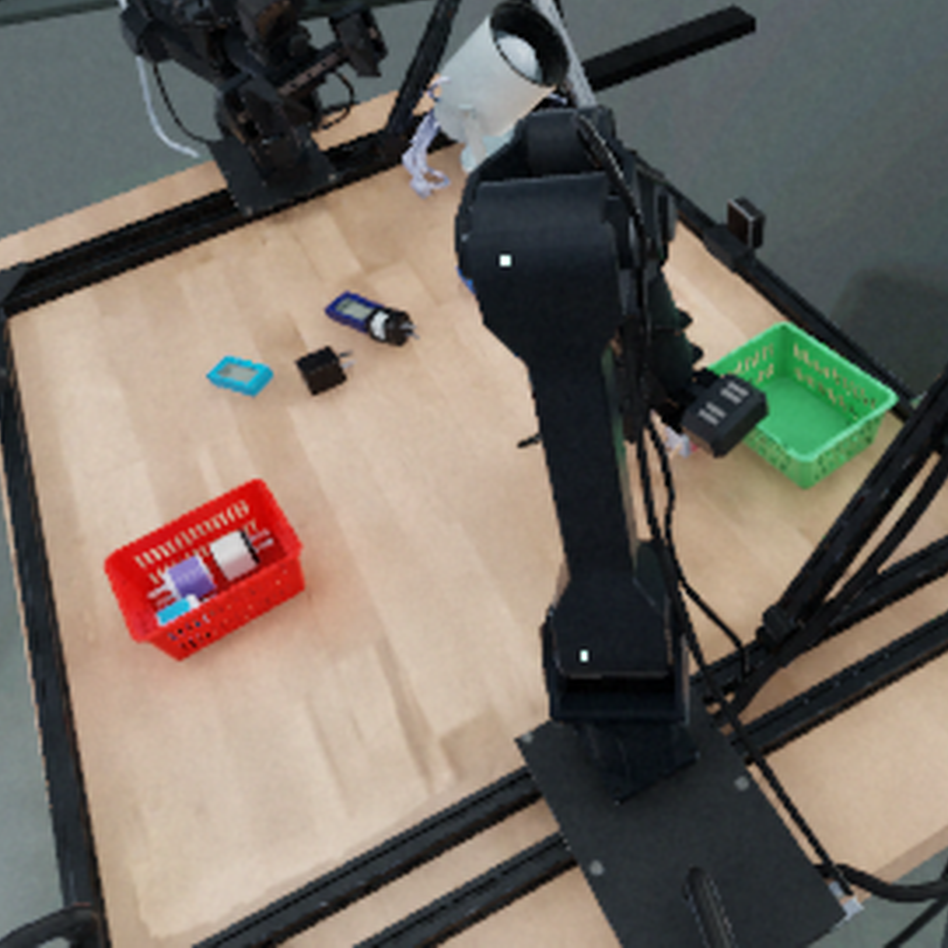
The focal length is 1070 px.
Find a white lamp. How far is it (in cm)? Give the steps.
Pixel: (480, 120)
Edge pixels: (412, 140), (559, 34)
Span in the image = √((559 - 412)² + (140 - 34)²) = 181 px
Actual span ≈ 22.0 cm
Distance from the camera = focal length · actual span / span in the image = 1070 · 22.0 / 181 = 130.1 cm
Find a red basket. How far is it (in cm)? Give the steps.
Pixel: (131, 589)
Edge pixels: (125, 618), (289, 527)
Span in the image = √((289 - 125)² + (618 - 527)²) = 188 px
Actual span ≈ 14.2 cm
Distance from the camera = focal length · actual span / span in the image = 1070 · 14.2 / 188 = 80.8 cm
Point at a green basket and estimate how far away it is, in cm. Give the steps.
Pixel: (802, 435)
Edge pixels: (723, 357), (863, 450)
Span in the image = √((863 - 723)² + (450 - 357)²) = 168 px
Actual span ≈ 14.8 cm
Distance from the camera = focal length · actual span / span in the image = 1070 · 14.8 / 168 = 94.3 cm
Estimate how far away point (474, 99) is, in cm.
123.0
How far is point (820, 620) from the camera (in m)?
0.748
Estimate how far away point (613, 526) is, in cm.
58.8
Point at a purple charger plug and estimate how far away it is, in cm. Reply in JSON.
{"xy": [204, 582], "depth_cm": 89.6}
